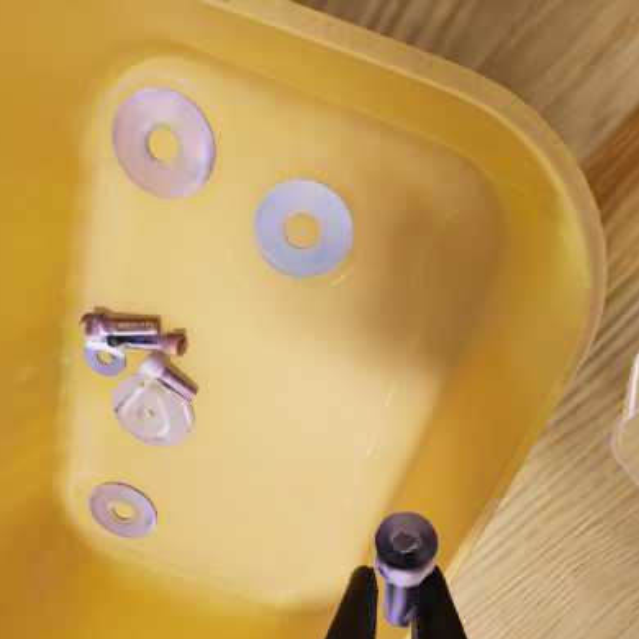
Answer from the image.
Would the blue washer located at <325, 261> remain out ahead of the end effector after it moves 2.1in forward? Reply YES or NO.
YES

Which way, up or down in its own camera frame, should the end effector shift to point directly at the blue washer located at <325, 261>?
Up

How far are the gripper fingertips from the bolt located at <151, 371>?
5in

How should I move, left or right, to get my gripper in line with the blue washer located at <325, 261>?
Left

